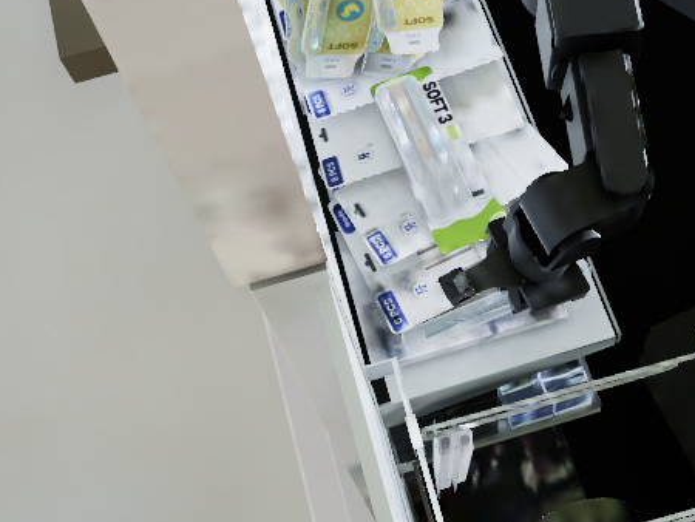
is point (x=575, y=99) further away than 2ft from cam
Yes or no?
Yes
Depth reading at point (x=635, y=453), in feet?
7.6
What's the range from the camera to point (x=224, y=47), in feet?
2.1
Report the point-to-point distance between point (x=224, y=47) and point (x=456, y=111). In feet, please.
2.4
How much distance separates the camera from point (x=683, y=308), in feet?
7.9
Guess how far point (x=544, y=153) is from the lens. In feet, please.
4.3
